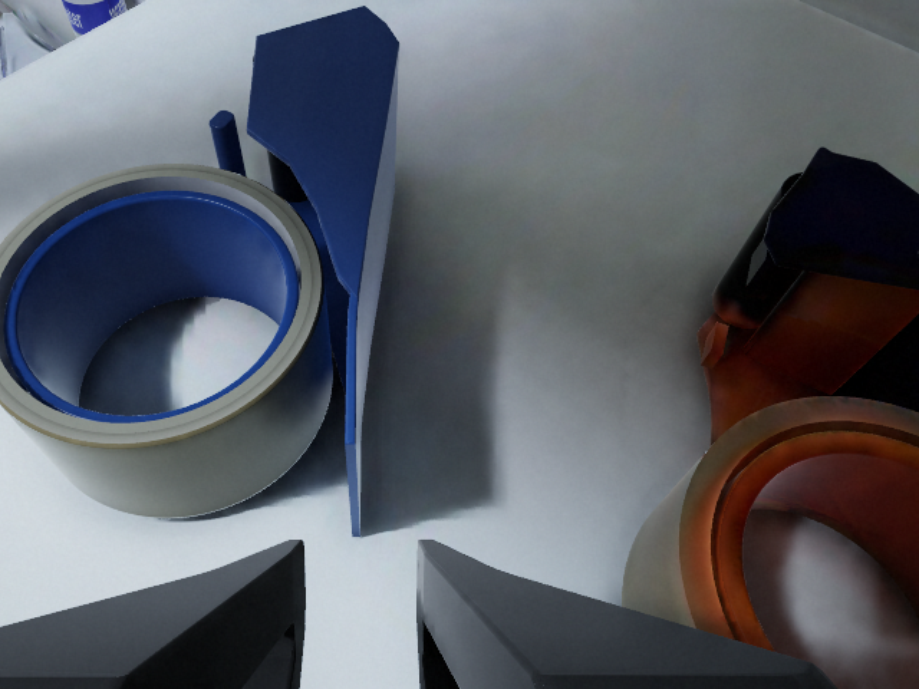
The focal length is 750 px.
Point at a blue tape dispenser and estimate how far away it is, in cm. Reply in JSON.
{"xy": [325, 134], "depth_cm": 20.2}
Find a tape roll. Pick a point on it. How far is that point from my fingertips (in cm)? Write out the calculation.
Where the fingertips would meet: pixel (361, 577), depth ≈ 12.0 cm
Tape roll: pixel (200, 478), depth ≈ 18.4 cm
Ahead = object depth - fingertip depth = 18.4 - 12.0 = 6.4 cm
Right of the fingertips ≈ -4.1 cm
Down from the fingertips ≈ -0.4 cm
Straight-line distance = √(ahead² + right² + down²) = √(6.4² + (-4.1)² + (-0.4)²) = 7.6 cm
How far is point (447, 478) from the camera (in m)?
0.21
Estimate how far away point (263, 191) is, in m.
0.20
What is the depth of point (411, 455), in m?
0.22
